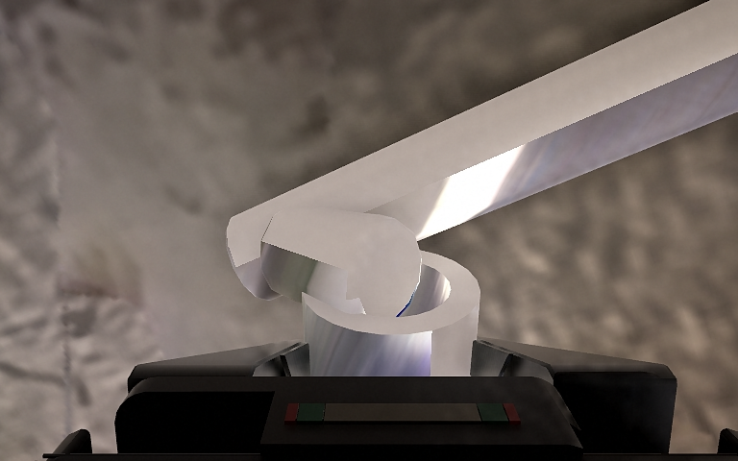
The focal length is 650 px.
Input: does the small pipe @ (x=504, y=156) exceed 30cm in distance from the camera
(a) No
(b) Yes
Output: (a)
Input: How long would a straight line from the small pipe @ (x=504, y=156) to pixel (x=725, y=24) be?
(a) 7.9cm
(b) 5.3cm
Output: (b)
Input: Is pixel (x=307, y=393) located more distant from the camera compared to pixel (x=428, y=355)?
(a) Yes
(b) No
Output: (b)
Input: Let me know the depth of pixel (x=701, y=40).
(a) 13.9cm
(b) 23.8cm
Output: (a)
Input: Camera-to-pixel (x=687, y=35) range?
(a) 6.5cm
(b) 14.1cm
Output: (b)
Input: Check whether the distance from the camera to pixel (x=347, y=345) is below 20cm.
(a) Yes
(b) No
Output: (a)
